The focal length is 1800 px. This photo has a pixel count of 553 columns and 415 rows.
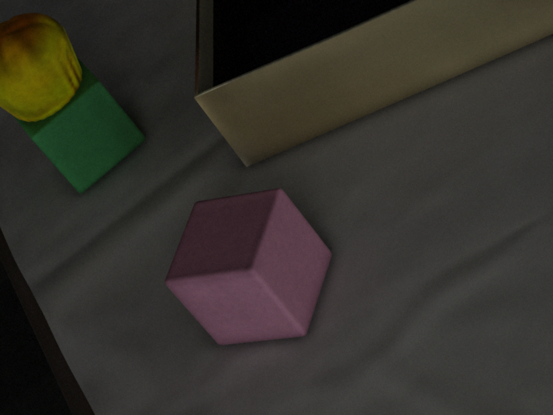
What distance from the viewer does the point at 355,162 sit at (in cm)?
110.6

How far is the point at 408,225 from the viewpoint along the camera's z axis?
1.04 m

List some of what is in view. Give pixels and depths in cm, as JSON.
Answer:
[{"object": "pink cube", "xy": [233, 276], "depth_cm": 99.6}, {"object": "green cube", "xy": [77, 154], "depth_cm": 121.9}]

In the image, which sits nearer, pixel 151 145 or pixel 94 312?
pixel 94 312

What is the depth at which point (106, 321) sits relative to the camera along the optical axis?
1129 mm

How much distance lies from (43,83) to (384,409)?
36.3cm

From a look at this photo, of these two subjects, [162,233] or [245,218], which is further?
[162,233]

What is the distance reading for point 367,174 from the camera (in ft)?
3.58

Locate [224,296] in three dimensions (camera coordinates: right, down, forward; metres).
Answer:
(-0.029, 0.050, 1.014)

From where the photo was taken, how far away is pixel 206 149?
119.6 centimetres

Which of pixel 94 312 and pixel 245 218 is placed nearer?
pixel 245 218

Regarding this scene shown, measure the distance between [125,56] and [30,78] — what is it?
0.16 m

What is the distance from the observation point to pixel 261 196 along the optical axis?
1026 mm

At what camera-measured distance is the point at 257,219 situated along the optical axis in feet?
3.33

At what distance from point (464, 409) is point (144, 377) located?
23.0 cm

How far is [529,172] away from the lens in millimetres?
1019

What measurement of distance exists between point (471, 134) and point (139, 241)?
0.24m

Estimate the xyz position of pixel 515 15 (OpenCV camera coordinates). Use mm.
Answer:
(143, -115, 1077)
